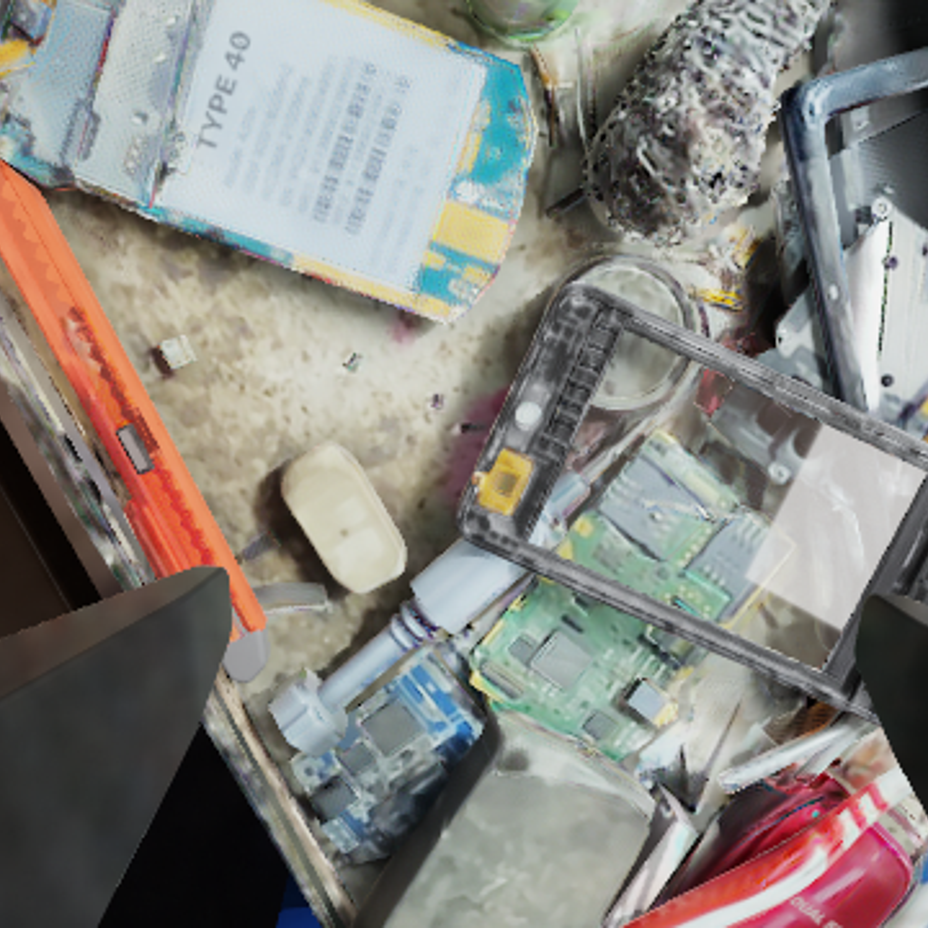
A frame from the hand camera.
tool-frame up/down offset to the small blue circuit board at (357, 802):
Down 88 millimeters.
wrist frame vert delta from the tool axis to the phone component at (382, 179):
Up 59 millimeters.
the small blue circuit board at (357, 802) lateral offset from the gripper axis:
Left 41 millimeters.
TCP lateral offset to the red utility knife:
Left 97 millimeters.
in-plane offset from the gripper axis to the surface at (403, 52):
Left 28 millimeters; up 86 millimeters.
camera-to-phone component at (382, 179) distance:
175 millimeters.
left or right from the fingertips to the phone component at (382, 179):
Left.
